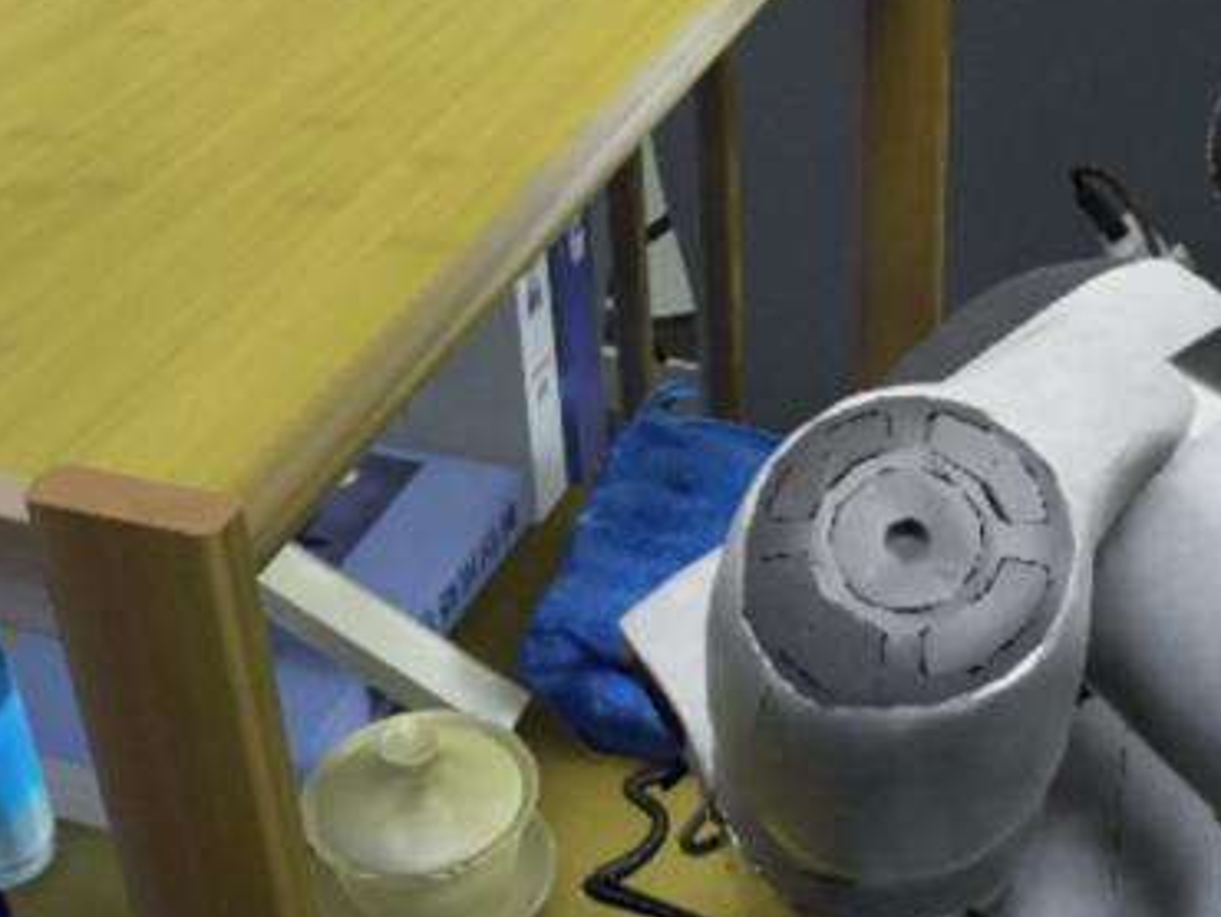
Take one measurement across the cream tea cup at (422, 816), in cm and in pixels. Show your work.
Actual span ≈ 8.9 cm
Endpoints: (340, 880), (521, 740)
Span in pixels = √((521 − 340)² + (880 − 740)²) = 229 px
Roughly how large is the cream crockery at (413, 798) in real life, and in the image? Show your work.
Actual span ≈ 7.9 cm
Endpoints: (320, 798), (521, 798)
Span in pixels = 521 − 320 = 201 px
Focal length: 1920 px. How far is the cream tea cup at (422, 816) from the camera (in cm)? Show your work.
Distance = focal length × actual span / span in pixels = 1920 × 8.9 / 229 = 74.6 cm
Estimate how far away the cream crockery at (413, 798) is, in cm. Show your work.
Distance = focal length × actual span / span in pixels = 1920 × 7.9 / 201 = 75.5 cm
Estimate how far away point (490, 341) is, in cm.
96.3
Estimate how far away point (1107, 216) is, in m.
0.810
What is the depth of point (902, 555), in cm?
40.2
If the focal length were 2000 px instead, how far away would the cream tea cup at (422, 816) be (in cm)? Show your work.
Distance = focal length × actual span / span in pixels = 2000 × 8.9 / 229 = 77.7 cm
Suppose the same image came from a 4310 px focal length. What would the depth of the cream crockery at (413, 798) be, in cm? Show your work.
Distance = focal length × actual span / span in pixels = 4310 × 7.9 / 201 = 169.4 cm
